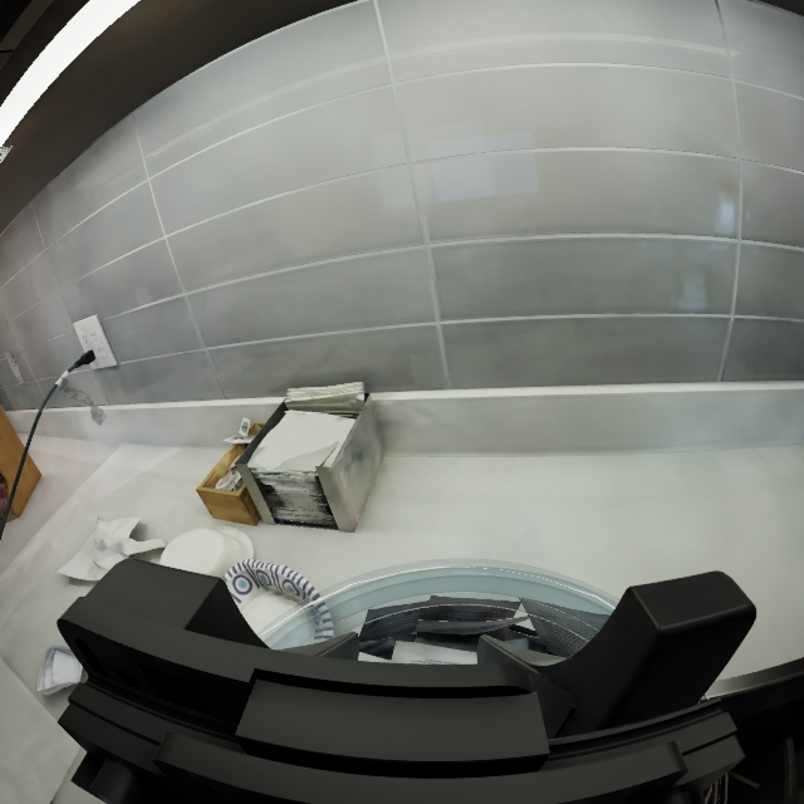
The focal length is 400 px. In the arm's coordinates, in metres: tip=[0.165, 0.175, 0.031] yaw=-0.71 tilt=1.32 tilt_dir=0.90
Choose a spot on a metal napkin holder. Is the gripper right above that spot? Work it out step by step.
Metal napkin holder: at (364, 442)
Spot straight below the gripper: (427, 667)
Offset right in the image ≈ -0.105 m
Offset up in the image ≈ 0.358 m
Image right, in the arm's axes = (cos(yaw), sin(yaw)) = (cos(-0.71), sin(-0.71)) = (0.758, -0.652)
Image up, in the arm's axes = (-sin(yaw), cos(yaw)) = (0.652, 0.758)
Move = offset right × image right + offset up × image up = -0.105 × (0.758, -0.652) + 0.358 × (0.652, 0.758) = (0.154, 0.340) m
Target = tip + move = (0.165, 0.175) + (0.154, 0.340) = (0.319, 0.515) m
Length of the move = √(0.154² + 0.340²) = 0.373 m
Lined up (within 0.02 m)? 0.373 ≥ 0.02, so no
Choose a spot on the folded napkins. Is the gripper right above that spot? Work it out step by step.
Folded napkins: at (341, 398)
Spot straight below the gripper: (427, 667)
Offset right in the image ≈ -0.134 m
Offset up in the image ≈ 0.403 m
Image right, in the arm's axes = (cos(yaw), sin(yaw)) = (cos(-0.71), sin(-0.71)) = (0.758, -0.652)
Image up, in the arm's axes = (-sin(yaw), cos(yaw)) = (0.652, 0.758)
Move = offset right × image right + offset up × image up = -0.134 × (0.758, -0.652) + 0.403 × (0.652, 0.758) = (0.161, 0.393) m
Target = tip + move = (0.165, 0.175) + (0.161, 0.393) = (0.326, 0.568) m
Length of the move = √(0.161² + 0.393²) = 0.425 m
Lined up (within 0.02 m)? 0.425 ≥ 0.02, so no
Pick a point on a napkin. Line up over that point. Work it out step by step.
Napkin: at (269, 455)
Spot straight below the gripper: (427, 667)
Offset right in the image ≈ -0.219 m
Offset up in the image ≈ 0.308 m
Image right, in the arm's axes = (cos(yaw), sin(yaw)) = (cos(-0.71), sin(-0.71)) = (0.758, -0.652)
Image up, in the arm's axes = (-sin(yaw), cos(yaw)) = (0.652, 0.758)
Move = offset right × image right + offset up × image up = -0.219 × (0.758, -0.652) + 0.308 × (0.652, 0.758) = (0.035, 0.376) m
Target = tip + move = (0.165, 0.175) + (0.035, 0.376) = (0.200, 0.551) m
Length of the move = √(0.035² + 0.376²) = 0.378 m
Lined up already (within 0.02 m)? 0.378 ≥ 0.02, so no
